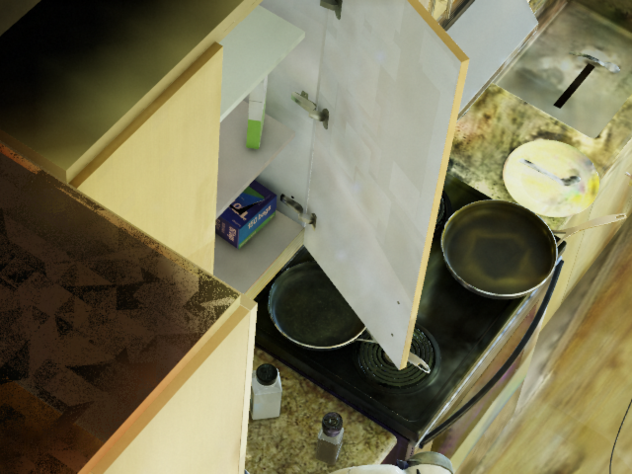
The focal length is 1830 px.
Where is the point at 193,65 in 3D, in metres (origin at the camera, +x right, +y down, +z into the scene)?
(-0.216, -0.300, 3.216)

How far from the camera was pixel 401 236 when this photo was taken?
149.48 inches

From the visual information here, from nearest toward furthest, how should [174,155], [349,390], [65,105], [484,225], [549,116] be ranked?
1. [65,105]
2. [174,155]
3. [349,390]
4. [484,225]
5. [549,116]

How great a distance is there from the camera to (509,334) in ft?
16.305

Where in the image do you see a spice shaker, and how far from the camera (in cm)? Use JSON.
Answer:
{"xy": [325, 444], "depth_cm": 455.0}

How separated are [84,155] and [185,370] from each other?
43.9 centimetres

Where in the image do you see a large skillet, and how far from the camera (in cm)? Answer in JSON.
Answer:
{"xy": [476, 237], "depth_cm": 498.9}

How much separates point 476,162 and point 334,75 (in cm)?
153.8

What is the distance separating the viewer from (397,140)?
362.4 centimetres

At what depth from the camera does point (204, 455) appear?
3117 mm

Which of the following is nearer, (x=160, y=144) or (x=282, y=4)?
(x=160, y=144)

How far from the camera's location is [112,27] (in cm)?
321.2

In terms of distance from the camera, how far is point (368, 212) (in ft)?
12.763

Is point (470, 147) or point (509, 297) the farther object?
point (470, 147)

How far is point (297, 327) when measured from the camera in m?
4.777

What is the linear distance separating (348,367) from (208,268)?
3.409 ft

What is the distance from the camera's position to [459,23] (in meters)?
4.319

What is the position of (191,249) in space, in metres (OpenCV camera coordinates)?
(-0.248, 0.024, 3.635)

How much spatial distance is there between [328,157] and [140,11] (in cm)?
82.2
